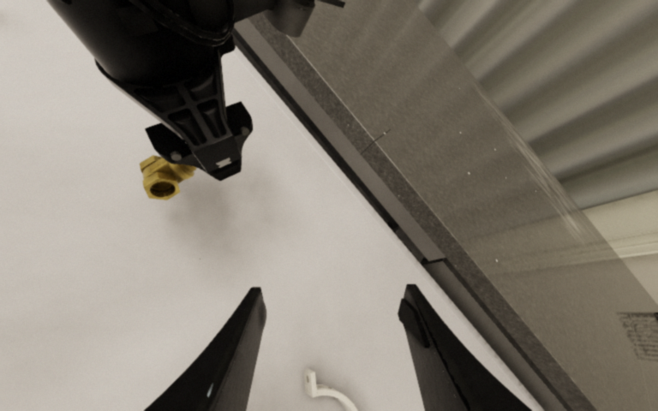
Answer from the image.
(1) What depth does the camera see the surface at (164, 130) at? I need it in cm.
Solution: 13.3 centimetres
(2) What depth does the camera see the surface at (280, 182) at? I need it in cm.
Solution: 33.9 centimetres
(3) What depth does the camera see the surface at (352, 295) at? I need it in cm.
Solution: 32.4 centimetres
(4) The surface at (164, 130) — left of the gripper or not?
Solution: Yes
(5) Are the gripper and the surface at (280, 182) aligned to within 4 centimetres?
Solution: No
(6) To get my fingers lined up with the surface at (352, 295), which way and how far do I move sideways? I need it in cm.
Solution: Right: 3.0 centimetres
(7) on the wrist cam picture how far up or down is the surface at (164, 130) from where the fingers aim
I need it in cm.
Solution: Up: 7.0 centimetres
